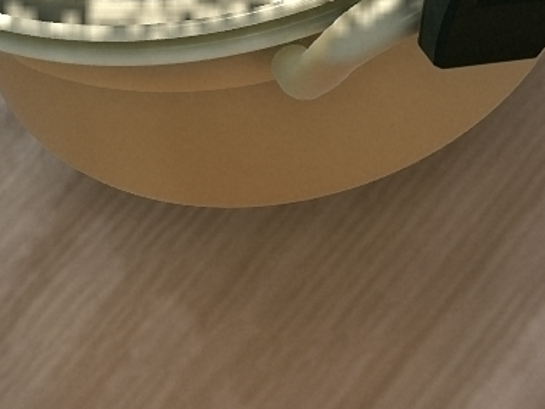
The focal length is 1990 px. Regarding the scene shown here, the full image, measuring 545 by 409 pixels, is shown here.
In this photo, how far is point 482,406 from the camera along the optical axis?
39.7cm

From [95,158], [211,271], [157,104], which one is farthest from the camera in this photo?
[211,271]

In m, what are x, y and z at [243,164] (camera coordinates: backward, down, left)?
(-0.383, -0.008, 0.006)

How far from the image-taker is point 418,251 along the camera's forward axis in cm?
42.4

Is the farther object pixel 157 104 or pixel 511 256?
pixel 511 256

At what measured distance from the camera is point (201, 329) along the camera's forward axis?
1.389ft

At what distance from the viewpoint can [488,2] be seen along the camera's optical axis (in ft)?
0.98

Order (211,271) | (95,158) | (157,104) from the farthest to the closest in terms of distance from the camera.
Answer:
(211,271) > (95,158) > (157,104)

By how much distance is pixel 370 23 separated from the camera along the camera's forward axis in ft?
1.01

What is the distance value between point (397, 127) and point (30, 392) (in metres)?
0.10

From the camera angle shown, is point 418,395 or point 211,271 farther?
point 211,271

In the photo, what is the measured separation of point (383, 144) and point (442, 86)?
0.02m

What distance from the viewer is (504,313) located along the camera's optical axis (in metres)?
0.41

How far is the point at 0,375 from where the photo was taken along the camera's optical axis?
16.82 inches

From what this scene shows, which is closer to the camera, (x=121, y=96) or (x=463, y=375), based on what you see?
(x=121, y=96)

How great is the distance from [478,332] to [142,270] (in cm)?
7.7

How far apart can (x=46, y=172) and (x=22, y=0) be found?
11.4 centimetres

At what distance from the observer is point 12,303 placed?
43.9 cm

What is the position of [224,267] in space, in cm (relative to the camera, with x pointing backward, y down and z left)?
(-43.2, 1.4, 1.0)

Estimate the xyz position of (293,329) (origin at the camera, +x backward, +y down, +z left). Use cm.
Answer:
(-41.8, 2.6, -0.4)

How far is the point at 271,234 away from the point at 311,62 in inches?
4.73

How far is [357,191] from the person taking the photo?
0.44 m

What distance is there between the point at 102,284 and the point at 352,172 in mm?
75
